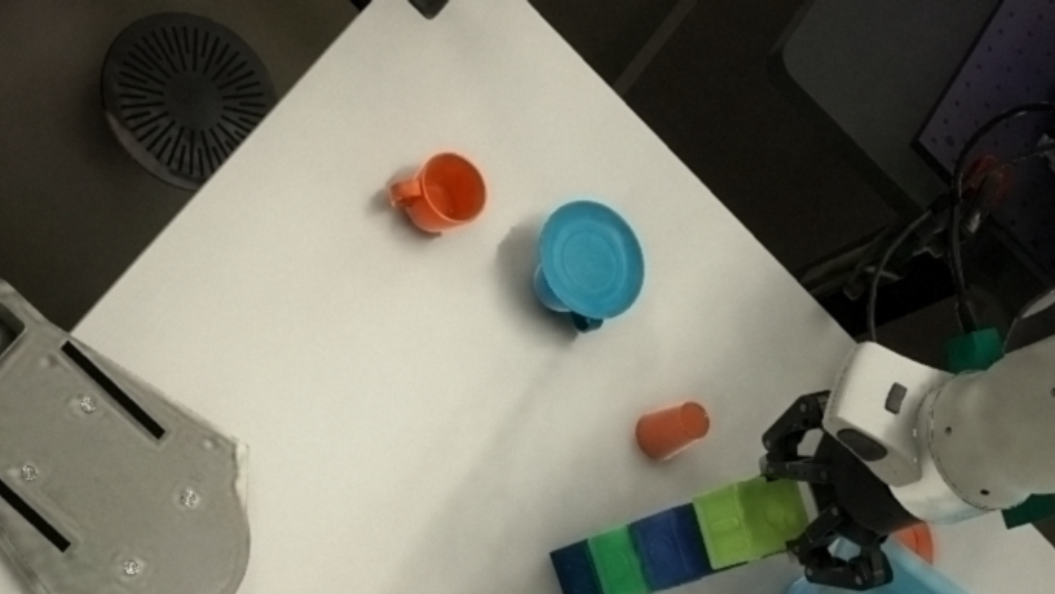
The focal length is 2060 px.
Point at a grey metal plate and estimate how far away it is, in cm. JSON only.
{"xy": [128, 554], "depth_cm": 144.1}
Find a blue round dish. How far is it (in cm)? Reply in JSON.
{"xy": [589, 238], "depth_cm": 166.2}
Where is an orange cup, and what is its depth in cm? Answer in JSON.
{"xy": [454, 185], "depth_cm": 165.4}
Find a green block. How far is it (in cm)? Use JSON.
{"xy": [759, 526], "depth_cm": 143.7}
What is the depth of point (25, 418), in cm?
143.1
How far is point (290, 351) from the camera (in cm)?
156.4
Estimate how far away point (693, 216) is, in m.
1.778
